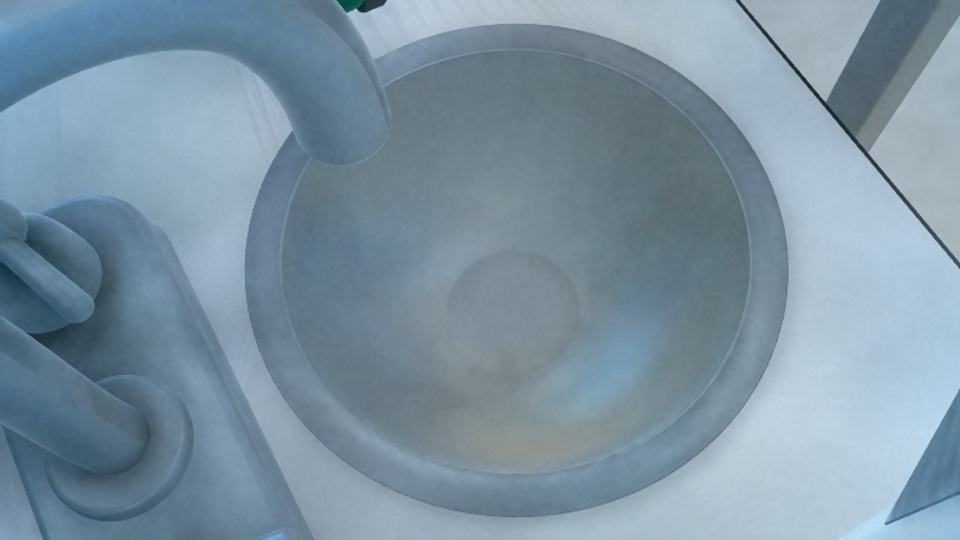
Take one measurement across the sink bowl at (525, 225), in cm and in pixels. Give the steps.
True span ≈ 16.0 cm
Opposite edges: (322, 442), (715, 102)
Apparent span = √((715 − 322)² + (442 − 102)²) = 520 px
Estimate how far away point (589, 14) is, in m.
0.316
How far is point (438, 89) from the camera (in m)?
0.318
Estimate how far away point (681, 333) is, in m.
0.304
